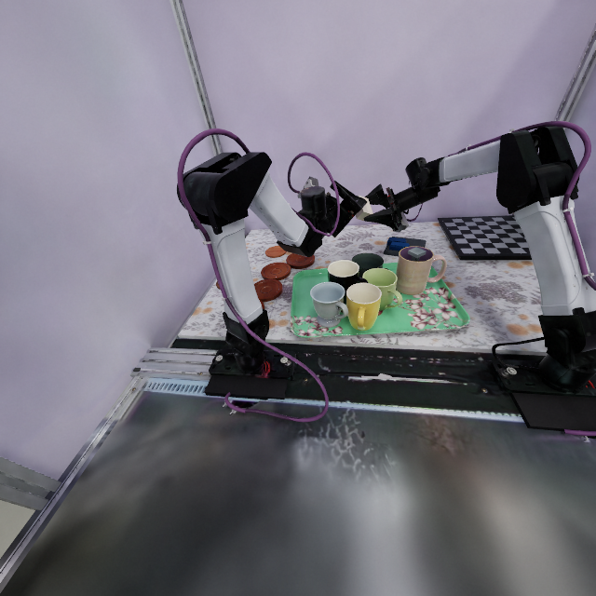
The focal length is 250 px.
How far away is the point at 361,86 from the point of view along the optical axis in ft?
2.746

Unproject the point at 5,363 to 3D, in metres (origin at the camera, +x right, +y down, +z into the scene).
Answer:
(-0.462, 0.104, 0.389)

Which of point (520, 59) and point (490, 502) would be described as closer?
point (490, 502)

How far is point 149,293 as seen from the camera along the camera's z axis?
26.66 inches

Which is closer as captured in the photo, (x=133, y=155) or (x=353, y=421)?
(x=353, y=421)

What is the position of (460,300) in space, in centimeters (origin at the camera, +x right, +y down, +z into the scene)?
(45.0, 0.6, 68.4)

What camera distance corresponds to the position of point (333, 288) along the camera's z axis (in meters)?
0.650

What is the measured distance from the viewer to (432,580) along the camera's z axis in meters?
0.307

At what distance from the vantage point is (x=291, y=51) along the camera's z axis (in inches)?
31.79

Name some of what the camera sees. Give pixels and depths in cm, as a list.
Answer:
- brown coaster (263,291): 81.2 cm
- yellow cup (362,299): 64.8 cm
- light blue cup (332,304): 59.3 cm

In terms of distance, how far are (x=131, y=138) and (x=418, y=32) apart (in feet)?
2.898

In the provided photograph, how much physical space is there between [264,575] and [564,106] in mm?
1392

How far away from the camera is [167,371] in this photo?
0.615m

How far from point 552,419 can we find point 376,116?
98.4 cm

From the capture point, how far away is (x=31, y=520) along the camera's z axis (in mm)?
407

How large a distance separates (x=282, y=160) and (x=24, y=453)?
109.7 cm

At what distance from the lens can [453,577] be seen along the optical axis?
306 millimetres

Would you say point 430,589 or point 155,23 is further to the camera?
point 155,23
